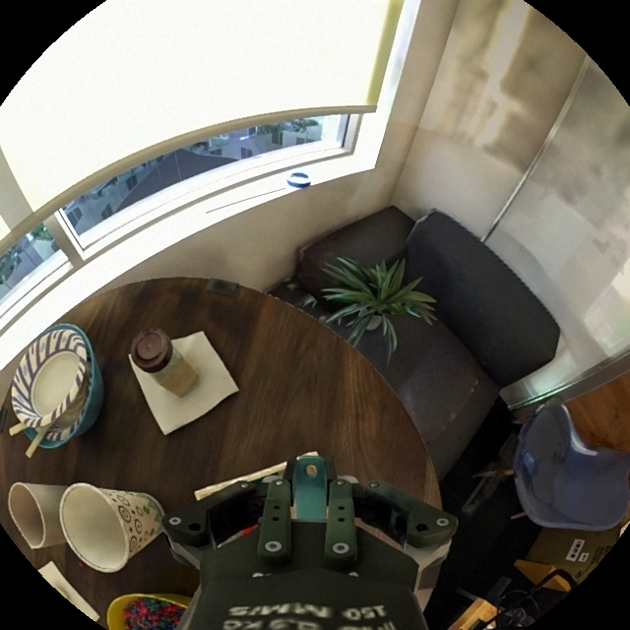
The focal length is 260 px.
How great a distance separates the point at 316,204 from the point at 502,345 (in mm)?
1053

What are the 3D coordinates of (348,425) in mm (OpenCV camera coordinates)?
(43, 141, 309)

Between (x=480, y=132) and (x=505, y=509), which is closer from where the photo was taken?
(x=480, y=132)

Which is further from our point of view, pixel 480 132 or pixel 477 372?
pixel 477 372

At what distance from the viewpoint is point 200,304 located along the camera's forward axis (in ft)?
1.221

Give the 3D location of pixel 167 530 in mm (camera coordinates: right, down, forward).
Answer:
(-63, 92, 71)

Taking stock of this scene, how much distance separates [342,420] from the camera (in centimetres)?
31.2

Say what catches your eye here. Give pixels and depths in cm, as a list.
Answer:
- blue bowl (95, 390): 23.3 cm
- spice jar (180, 374): 25.7 cm
- potted plant (376, 296): 101.8 cm
- patterned bowl (45, 395): 20.9 cm
- chair (556, 451): 85.4 cm
- patterned paper cup (101, 515): 15.8 cm

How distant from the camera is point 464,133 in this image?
0.846 metres

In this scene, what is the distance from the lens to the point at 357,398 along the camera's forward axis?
12.98 inches

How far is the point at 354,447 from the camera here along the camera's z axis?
29.5 centimetres

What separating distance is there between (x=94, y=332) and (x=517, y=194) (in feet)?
4.748

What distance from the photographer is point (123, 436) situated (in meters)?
0.254

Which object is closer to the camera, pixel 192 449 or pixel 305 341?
pixel 192 449

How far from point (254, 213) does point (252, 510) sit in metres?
0.875

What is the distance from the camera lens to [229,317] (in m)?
0.368

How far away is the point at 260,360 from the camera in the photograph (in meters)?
0.340

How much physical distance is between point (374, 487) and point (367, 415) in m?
0.209
